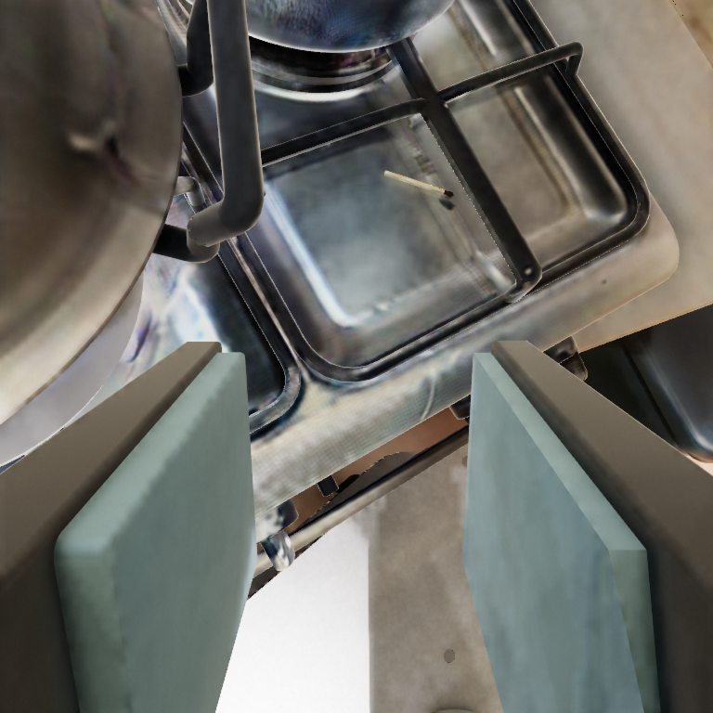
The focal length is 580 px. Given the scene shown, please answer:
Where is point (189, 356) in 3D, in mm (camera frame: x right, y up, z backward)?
(-18, 0, -61)

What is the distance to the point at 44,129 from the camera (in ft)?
0.38

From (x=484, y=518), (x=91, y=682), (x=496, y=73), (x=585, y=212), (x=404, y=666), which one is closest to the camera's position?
(x=91, y=682)

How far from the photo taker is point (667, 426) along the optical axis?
2.430 ft

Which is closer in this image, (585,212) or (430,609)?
(585,212)

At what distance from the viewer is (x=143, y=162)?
13.5cm

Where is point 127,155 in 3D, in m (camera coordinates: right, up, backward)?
(-0.053, 0.047, -0.134)

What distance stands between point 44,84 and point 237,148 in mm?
43

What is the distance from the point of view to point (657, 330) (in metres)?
0.71

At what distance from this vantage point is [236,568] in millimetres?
62

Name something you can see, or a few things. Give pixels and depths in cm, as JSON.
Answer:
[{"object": "grate", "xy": [512, 250], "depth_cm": 28.1}, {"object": "oven door", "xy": [444, 447], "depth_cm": 44.0}]

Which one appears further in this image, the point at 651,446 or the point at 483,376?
the point at 483,376

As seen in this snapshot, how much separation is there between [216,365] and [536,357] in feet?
0.11

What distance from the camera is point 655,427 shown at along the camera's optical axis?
0.76 meters

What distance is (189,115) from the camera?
0.958 feet

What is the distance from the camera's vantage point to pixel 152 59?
0.14m

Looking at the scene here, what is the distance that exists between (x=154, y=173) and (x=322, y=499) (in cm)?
91.6

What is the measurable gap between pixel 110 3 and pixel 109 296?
79 millimetres
